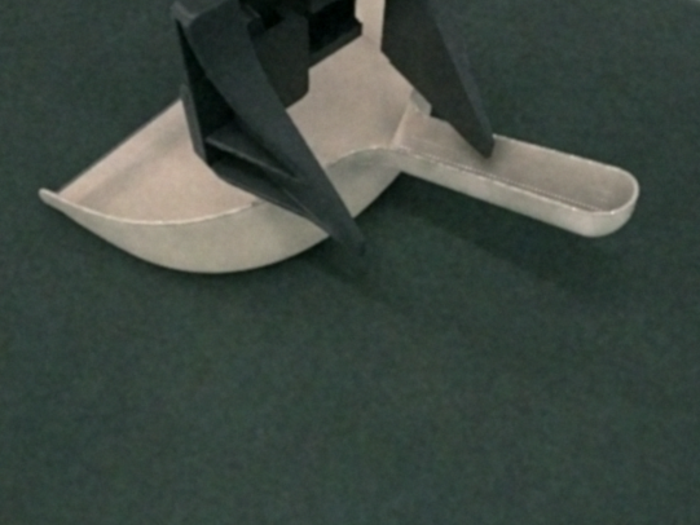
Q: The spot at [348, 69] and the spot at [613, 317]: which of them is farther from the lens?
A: The spot at [348, 69]
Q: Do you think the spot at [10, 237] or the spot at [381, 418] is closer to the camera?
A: The spot at [381, 418]
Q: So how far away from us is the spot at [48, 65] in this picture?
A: 0.554 m
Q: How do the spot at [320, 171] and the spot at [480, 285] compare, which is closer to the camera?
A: The spot at [320, 171]
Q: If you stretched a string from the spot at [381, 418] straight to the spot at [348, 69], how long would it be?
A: 0.237 m
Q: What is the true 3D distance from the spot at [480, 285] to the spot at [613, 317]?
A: 0.066 m
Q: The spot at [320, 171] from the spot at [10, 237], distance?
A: 0.224 m
